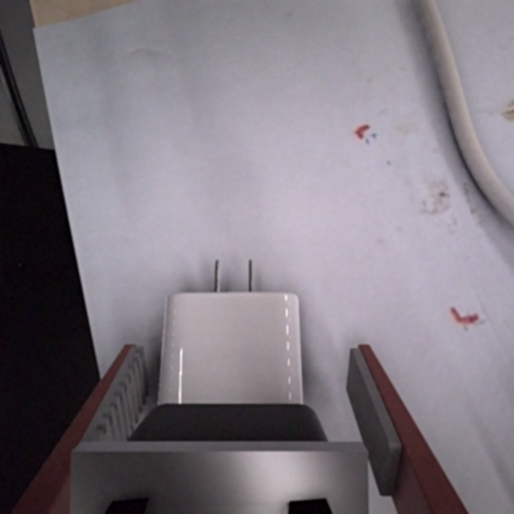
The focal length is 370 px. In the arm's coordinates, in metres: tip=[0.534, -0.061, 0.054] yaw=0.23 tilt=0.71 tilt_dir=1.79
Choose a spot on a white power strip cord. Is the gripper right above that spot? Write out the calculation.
White power strip cord: pixel (436, 29)
Where the gripper would land: (248, 370)
Error right in the picture ≈ 0.096 m
Error up in the picture ≈ 0.166 m
Picture right, in the arm's axes = (cos(yaw), sin(yaw)) = (cos(0.23), sin(0.23)) = (0.974, 0.228)
Picture up, in the arm's axes = (-sin(yaw), cos(yaw)) = (-0.228, 0.974)
Move = error right · picture right + error up · picture up = 0.096 · (0.974, 0.228) + 0.166 · (-0.228, 0.974) = (0.056, 0.184) m
New position = tip + move = (0.534, -0.061) + (0.056, 0.184) = (0.590, 0.123) m
Length of the move = √(0.056² + 0.184²) = 0.192 m
Lined up (within 0.02 m)? 0.192 ≥ 0.02, so no
